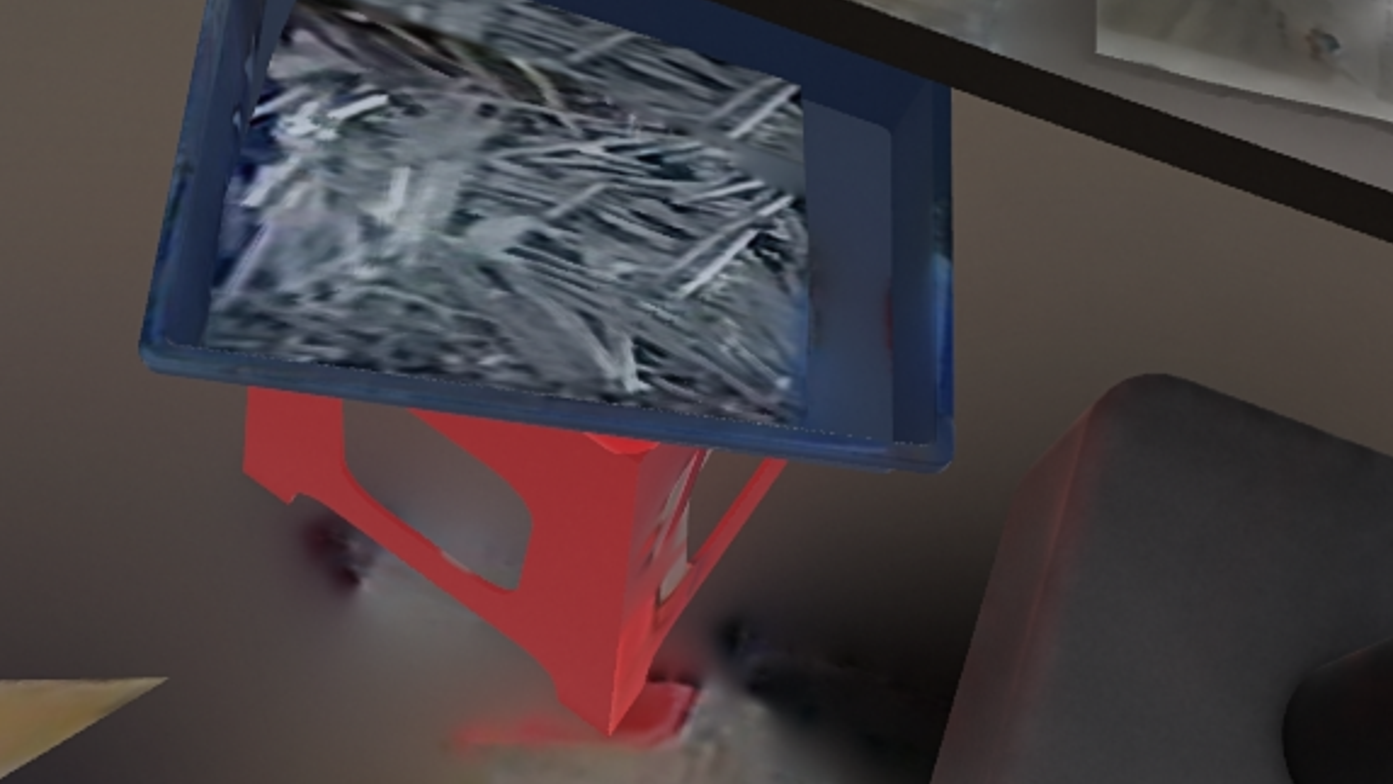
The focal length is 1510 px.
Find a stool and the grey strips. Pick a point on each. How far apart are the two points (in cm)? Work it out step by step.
Stool: at (610, 491), depth ≈ 89.5 cm
Grey strips: at (639, 180), depth ≈ 87.9 cm
Difference in the image plane ≈ 18.4 cm
Depth difference = 89.5 − 87.9 = 1.6 cm
Straight-line distance = √(difference in the image plane² + depth difference²) = √(18.4² + 1.6²) = 18.5 cm
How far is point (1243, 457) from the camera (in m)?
1.096
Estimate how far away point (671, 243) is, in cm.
86.3
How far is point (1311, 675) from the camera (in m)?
1.024
